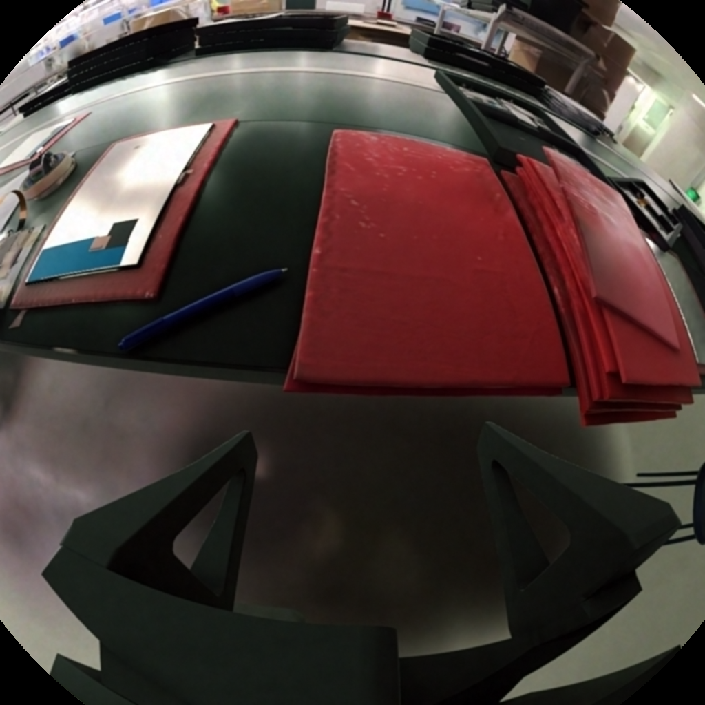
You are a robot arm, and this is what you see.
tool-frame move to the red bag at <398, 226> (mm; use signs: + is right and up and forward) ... [+28, +67, +161]
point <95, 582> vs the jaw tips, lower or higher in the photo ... lower
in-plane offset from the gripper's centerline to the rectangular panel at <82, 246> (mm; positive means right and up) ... [-255, +82]
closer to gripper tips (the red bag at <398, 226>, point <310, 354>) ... point <310, 354>
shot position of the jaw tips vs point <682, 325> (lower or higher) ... lower
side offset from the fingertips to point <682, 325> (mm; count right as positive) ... +395
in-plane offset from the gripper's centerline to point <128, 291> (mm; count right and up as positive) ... [-174, +39]
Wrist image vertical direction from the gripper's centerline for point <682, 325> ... up
